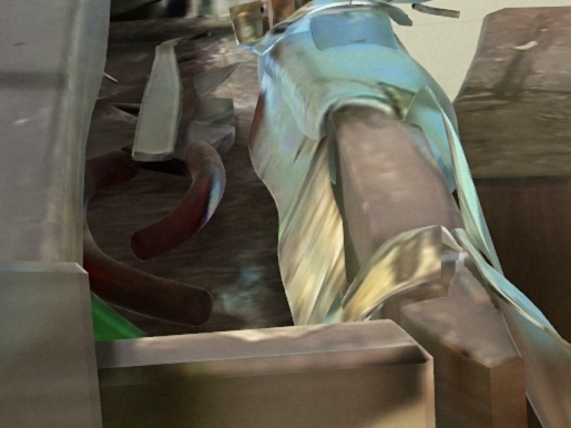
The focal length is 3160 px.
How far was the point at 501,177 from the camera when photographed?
64.4 cm

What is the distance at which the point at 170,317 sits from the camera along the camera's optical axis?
0.634 m

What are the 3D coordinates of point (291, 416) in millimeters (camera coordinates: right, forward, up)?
(1, 446, -29)

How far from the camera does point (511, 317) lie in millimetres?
492

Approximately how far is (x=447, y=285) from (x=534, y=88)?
0.238 metres

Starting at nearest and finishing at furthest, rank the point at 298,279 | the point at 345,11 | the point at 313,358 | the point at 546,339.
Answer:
the point at 313,358 → the point at 546,339 → the point at 298,279 → the point at 345,11

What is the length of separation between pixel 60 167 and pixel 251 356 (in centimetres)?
3.9

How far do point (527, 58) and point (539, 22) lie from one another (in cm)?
3.3

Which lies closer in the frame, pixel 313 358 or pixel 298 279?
pixel 313 358

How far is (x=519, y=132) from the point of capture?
67.5cm

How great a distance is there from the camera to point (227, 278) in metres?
0.668

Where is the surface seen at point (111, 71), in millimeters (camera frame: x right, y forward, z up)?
(-47, 856, 39)

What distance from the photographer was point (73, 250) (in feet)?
1.481

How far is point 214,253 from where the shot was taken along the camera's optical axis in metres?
0.687

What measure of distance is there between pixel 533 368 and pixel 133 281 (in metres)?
0.161

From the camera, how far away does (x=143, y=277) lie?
637mm

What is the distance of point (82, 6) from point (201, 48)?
311 mm

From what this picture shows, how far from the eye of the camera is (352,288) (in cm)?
49.0

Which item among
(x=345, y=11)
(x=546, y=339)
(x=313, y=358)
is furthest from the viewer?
(x=345, y=11)

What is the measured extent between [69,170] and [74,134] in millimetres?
38

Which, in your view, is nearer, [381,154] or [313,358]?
[313,358]

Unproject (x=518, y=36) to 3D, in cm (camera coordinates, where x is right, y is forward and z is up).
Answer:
(5.5, 75.4, 4.2)

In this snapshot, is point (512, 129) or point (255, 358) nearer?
point (255, 358)
